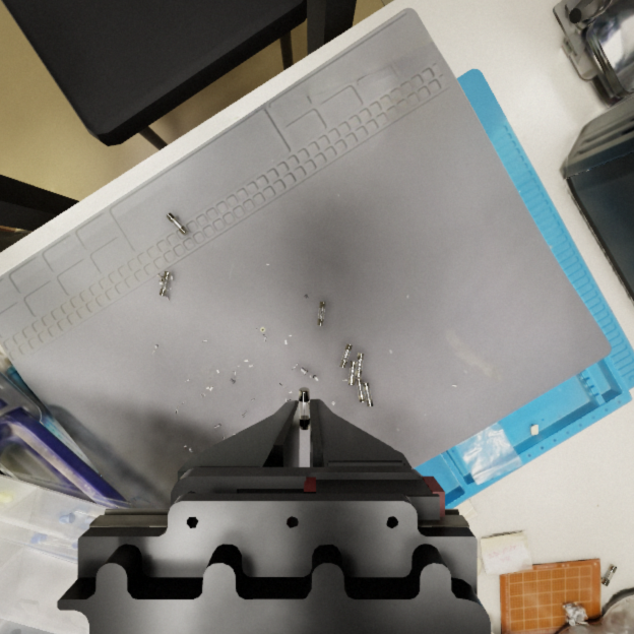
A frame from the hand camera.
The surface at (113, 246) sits 271 mm from the camera.
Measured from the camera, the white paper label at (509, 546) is 305 mm away.
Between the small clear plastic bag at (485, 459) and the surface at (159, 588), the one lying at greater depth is the small clear plastic bag at (485, 459).
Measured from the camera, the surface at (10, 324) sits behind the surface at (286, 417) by 142 mm.
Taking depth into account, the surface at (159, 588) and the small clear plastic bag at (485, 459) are 286 mm apart.
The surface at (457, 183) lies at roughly 269 mm from the camera.
